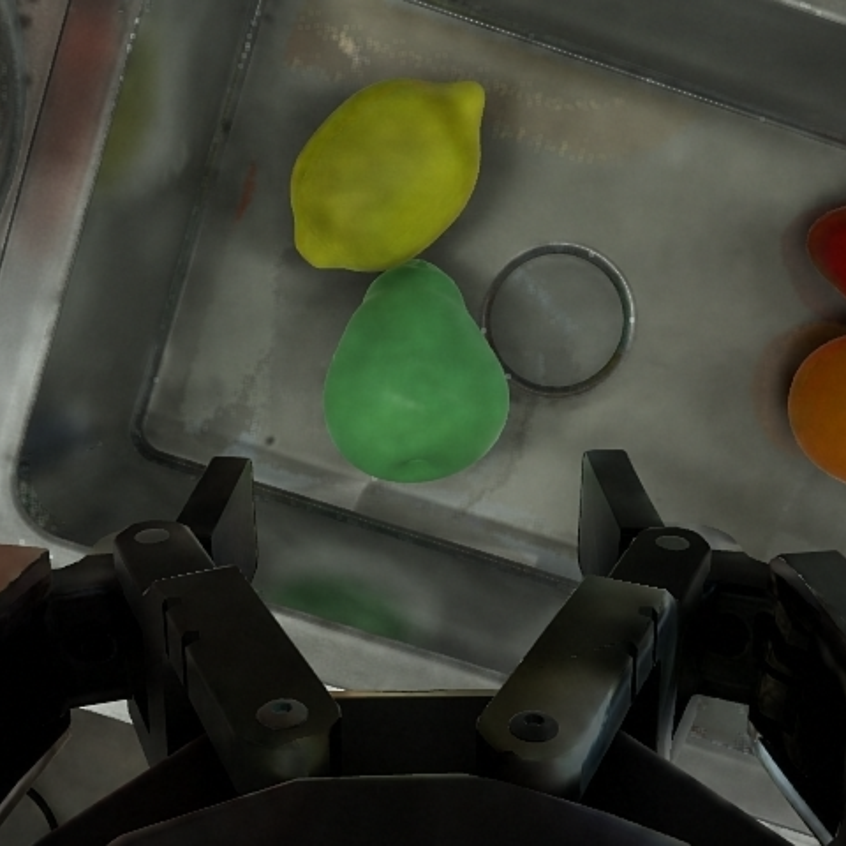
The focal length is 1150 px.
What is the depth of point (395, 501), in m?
0.326
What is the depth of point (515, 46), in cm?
30.7
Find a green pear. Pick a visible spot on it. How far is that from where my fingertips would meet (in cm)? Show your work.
Where the fingertips would meet: at (417, 505), depth ≈ 21.3 cm
Green pear: at (402, 344), depth ≈ 27.6 cm
Forward = object depth - fingertip depth = 27.6 - 21.3 = 6.3 cm
Right of the fingertips ≈ -0.4 cm
Down from the fingertips ≈ -3.4 cm
Straight-line distance = √(forward² + right² + down²) = √(6.3² + (-0.4)² + (-3.4)²) = 7.2 cm
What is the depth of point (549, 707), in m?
0.114
